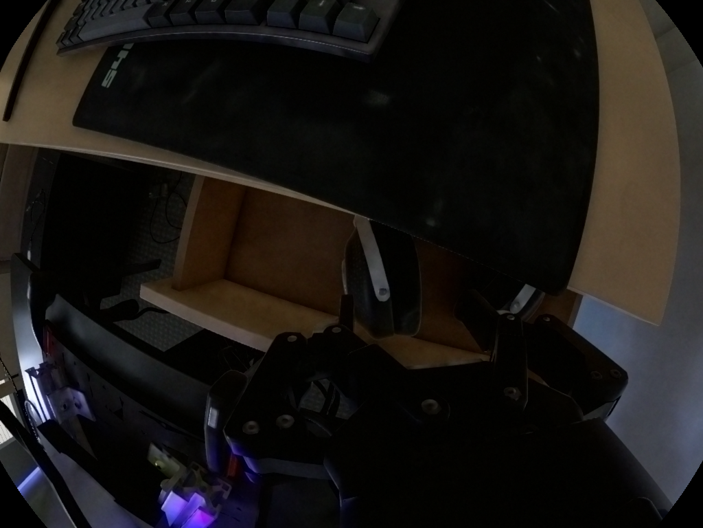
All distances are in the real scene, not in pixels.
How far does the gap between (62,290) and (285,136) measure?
0.300 meters

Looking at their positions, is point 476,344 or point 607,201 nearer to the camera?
point 607,201

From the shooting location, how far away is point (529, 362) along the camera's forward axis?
4.40 inches

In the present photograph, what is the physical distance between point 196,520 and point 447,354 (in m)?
0.286

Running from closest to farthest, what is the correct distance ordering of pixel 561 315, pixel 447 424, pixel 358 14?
pixel 447 424 < pixel 358 14 < pixel 561 315

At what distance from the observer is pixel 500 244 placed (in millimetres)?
130

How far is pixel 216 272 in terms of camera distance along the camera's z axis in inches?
10.98

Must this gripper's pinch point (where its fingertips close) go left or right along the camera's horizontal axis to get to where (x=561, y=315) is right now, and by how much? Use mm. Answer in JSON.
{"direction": "right", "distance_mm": 173}

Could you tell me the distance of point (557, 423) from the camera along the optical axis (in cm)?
5.6

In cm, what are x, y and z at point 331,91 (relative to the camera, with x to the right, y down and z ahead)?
(-1.0, -9.0, 12.6)

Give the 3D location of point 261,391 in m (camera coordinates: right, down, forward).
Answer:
(-0.028, 0.040, 0.079)

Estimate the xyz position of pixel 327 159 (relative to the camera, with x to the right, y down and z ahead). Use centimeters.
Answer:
(-1.2, -5.1, 13.0)

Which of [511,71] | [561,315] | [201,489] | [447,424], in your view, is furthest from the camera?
[561,315]

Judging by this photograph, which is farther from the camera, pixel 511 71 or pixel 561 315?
pixel 561 315

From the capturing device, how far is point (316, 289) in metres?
0.297

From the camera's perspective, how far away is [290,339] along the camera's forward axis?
0.108 m

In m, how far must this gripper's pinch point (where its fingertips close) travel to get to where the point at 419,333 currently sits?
0.147

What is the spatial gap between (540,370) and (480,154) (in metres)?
0.113

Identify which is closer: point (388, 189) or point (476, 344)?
point (388, 189)

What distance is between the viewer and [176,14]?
0.096m

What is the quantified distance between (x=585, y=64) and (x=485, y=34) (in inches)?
3.62

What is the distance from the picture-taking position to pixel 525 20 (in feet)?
0.377

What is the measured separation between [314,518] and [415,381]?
244 millimetres

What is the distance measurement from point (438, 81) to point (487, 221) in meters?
0.081

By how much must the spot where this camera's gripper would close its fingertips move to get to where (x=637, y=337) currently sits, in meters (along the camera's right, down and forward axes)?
(0.557, 0.130, 0.172)

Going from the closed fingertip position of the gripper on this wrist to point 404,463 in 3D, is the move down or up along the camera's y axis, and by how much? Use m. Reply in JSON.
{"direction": "down", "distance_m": 0.025}

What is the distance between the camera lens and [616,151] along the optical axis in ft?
0.407
